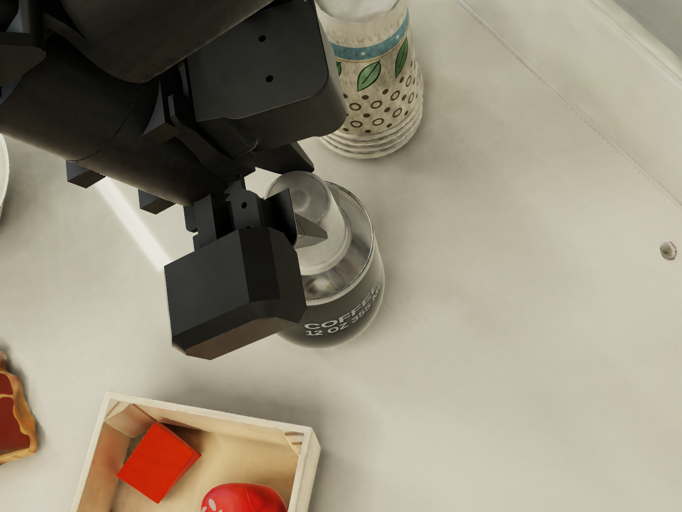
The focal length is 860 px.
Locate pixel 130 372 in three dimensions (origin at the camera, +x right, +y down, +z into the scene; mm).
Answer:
(-148, 82, 603)

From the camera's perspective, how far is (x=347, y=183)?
0.65 metres

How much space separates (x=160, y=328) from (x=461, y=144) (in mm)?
264

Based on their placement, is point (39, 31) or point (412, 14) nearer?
point (39, 31)

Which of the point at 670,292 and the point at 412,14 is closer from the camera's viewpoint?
the point at 670,292

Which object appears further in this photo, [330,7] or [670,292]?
[670,292]

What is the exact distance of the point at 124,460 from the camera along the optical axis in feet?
1.89

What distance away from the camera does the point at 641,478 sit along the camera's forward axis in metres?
0.55

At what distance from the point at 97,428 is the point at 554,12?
420 mm

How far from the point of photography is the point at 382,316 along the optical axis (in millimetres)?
608

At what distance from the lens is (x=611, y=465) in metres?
0.56

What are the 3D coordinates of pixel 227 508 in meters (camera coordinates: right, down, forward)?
(-0.067, 0.149, 0.508)

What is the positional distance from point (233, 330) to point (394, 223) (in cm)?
29.5

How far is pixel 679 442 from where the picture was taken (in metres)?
0.56

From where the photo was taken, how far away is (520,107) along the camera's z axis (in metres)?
0.67

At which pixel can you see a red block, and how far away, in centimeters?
(170, 453), 54.5 centimeters

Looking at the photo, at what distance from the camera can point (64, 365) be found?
1.996 ft

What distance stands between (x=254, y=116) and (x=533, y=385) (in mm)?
326
